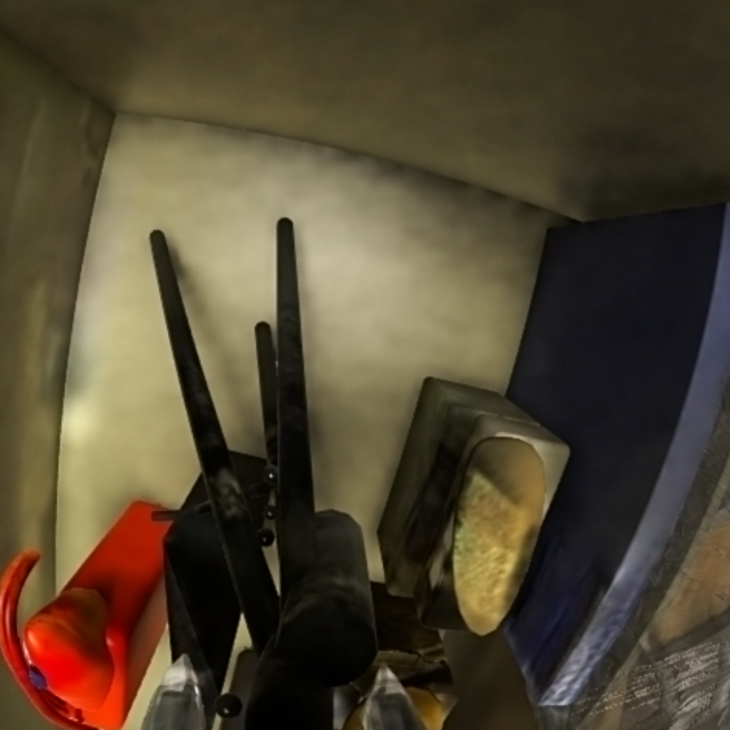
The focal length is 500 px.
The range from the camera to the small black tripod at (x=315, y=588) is 10.2 cm.
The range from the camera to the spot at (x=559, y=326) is 26.4 cm.
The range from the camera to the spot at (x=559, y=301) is 26.9 cm.
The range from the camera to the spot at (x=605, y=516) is 18.4 cm.
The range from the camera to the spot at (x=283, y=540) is 11.9 cm.
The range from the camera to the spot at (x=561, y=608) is 19.2 cm.
